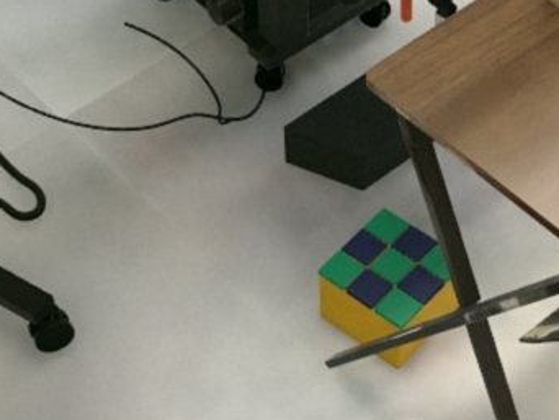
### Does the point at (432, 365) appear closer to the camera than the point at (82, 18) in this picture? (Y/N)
Y

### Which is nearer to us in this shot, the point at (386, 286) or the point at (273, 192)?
the point at (386, 286)

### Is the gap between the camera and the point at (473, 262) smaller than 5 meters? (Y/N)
Y

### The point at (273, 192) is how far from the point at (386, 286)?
0.40 meters

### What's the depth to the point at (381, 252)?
2.05 meters

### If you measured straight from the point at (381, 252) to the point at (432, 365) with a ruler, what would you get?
0.21 meters

